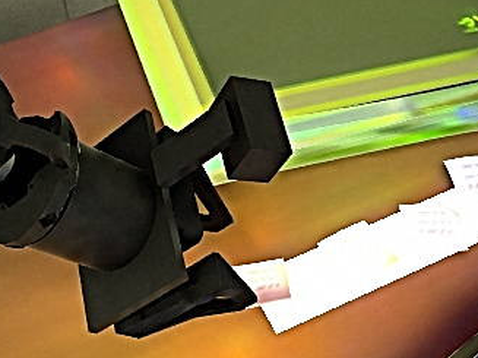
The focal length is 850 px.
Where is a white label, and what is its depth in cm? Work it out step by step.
Location: (439, 228)
Edge pixels: (403, 228), (463, 228)
Size in pixels = 463 - 403 = 60 px
Actual size: about 4.3 cm
Depth = focal length * actual size / size in pixels = 850 * 4.3 / 60 = 60.9 cm
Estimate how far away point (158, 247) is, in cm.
41.5
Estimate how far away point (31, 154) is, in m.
0.388
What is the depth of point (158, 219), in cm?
42.0
